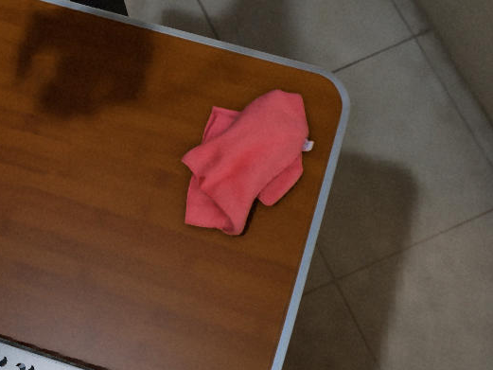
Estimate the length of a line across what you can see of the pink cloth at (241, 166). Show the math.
Physical size ≈ 17.7 cm
Endpoints: (206, 226), (285, 92)
Size in the image = √((285 - 206)² + (226 - 92)²) = 156 px
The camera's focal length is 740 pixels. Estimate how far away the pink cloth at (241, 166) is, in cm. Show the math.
Depth = focal length · physical size / size in the image = 740 · 17.7 / 156 = 84.0 cm
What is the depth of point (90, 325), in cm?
77.4
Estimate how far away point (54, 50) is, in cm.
88.1
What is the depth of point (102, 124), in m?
0.847
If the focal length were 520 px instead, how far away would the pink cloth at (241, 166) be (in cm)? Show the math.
Depth = focal length · physical size / size in the image = 520 · 17.7 / 156 = 59.0 cm
